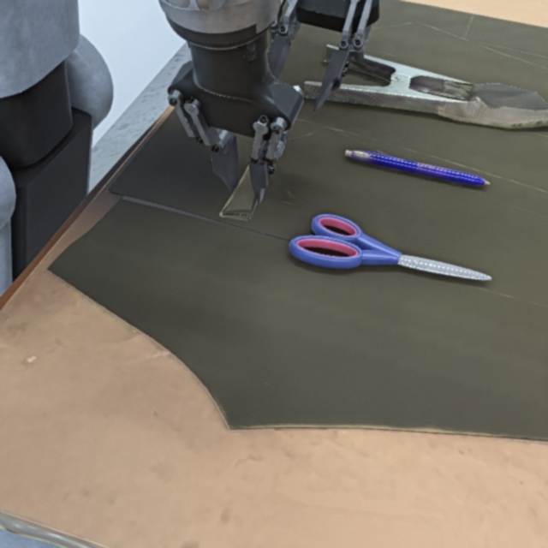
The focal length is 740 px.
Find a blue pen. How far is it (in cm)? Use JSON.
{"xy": [381, 160], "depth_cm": 77.9}
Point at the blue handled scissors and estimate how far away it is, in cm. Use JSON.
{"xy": [372, 247], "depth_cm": 67.5}
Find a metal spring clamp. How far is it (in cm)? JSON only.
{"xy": [404, 83], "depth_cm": 87.4}
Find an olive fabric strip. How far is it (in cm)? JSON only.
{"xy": [246, 194], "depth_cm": 59.4}
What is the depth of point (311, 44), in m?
0.98
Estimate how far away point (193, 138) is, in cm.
80.4
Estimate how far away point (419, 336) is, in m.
0.61
